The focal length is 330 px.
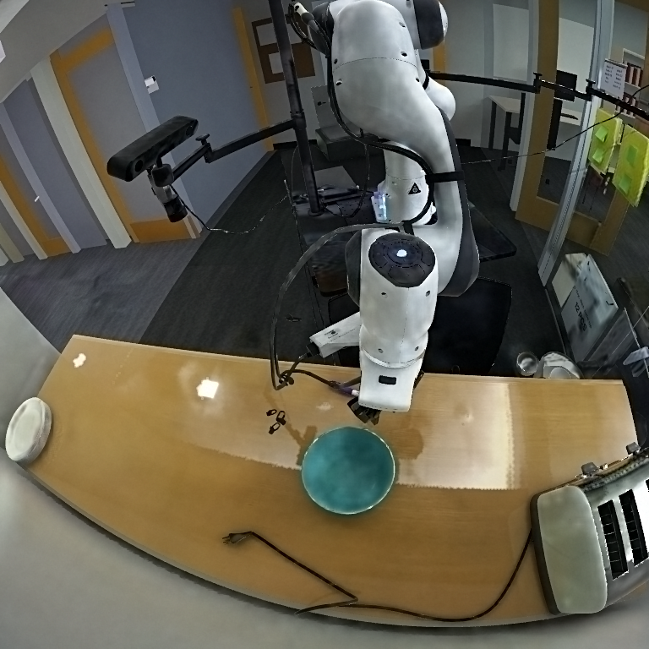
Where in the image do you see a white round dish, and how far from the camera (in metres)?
(20, 425), 0.739 metres

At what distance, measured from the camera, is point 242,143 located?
30.51 inches

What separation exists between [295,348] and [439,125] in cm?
160.2

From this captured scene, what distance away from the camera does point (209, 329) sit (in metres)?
2.06

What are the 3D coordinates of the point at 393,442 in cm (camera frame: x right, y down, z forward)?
(14.3, 24.5, 64.1)

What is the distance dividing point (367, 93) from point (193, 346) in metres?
1.94

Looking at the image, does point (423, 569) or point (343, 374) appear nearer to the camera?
point (423, 569)

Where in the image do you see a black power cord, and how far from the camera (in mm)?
(234, 540), 521 mm

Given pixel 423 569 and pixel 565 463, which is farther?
pixel 565 463

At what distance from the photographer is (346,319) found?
0.51 meters

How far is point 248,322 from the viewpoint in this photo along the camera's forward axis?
6.703ft

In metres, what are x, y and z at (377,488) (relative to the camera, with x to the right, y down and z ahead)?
(0.102, 0.316, 0.571)

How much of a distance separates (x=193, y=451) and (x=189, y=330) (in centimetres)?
153.7

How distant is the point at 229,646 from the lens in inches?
9.48

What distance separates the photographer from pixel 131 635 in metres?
0.18

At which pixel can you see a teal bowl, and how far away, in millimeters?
[358,479], 597 millimeters

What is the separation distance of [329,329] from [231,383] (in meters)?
0.41

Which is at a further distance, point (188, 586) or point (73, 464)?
point (73, 464)

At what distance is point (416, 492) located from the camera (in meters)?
0.56

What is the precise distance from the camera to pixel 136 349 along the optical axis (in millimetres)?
922
